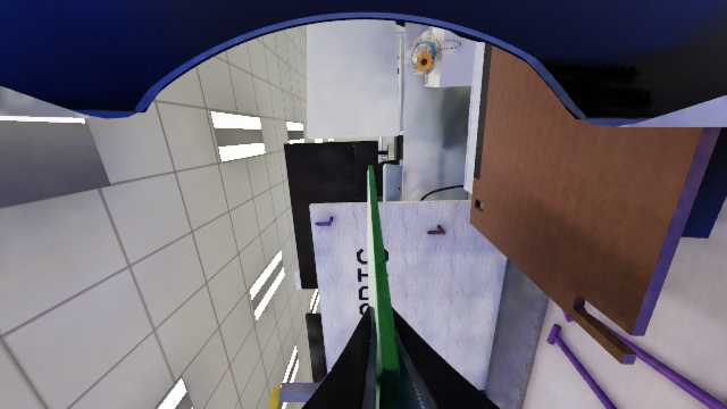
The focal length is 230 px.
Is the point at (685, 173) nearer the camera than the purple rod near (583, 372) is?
yes
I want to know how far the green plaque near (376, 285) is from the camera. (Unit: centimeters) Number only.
8.6
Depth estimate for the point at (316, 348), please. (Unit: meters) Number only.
0.883
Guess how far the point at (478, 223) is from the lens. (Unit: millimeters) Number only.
264
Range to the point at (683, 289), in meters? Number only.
0.172
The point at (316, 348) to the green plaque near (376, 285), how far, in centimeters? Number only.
97.4
